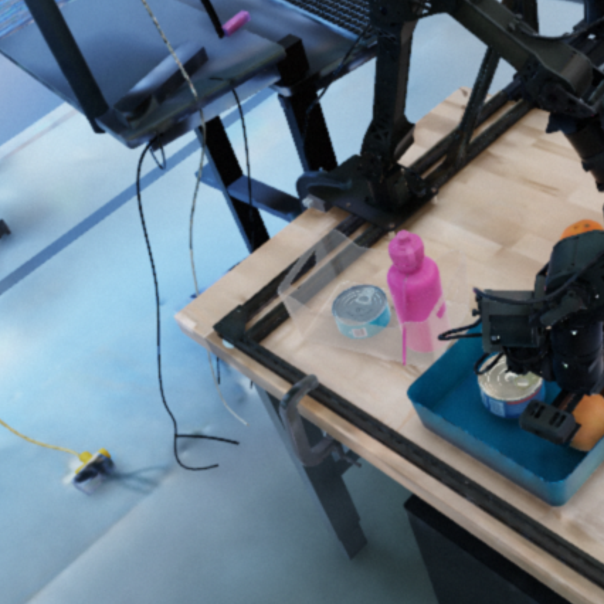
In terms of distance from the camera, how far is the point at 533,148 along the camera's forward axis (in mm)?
1521

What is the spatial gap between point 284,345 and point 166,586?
1010mm

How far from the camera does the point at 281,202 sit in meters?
2.381

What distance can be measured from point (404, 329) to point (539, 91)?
35.6 centimetres

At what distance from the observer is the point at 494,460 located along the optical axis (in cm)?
103.0

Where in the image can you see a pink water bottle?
(426, 288)

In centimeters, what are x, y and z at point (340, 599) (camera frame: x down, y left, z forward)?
(68.2, -9.0, 190.7)

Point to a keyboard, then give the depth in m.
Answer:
(340,6), 1.925 m

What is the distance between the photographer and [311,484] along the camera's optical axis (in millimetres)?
1752

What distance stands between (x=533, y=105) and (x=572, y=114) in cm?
52.4

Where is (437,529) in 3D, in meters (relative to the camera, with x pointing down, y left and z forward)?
(0.398, -0.237, 1.450)

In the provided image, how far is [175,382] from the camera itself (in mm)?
2582

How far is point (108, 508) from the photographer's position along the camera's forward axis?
2.303 metres

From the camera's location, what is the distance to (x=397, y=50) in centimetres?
123.5

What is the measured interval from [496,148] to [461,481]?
72.4 cm

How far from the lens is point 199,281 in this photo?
289.5 centimetres
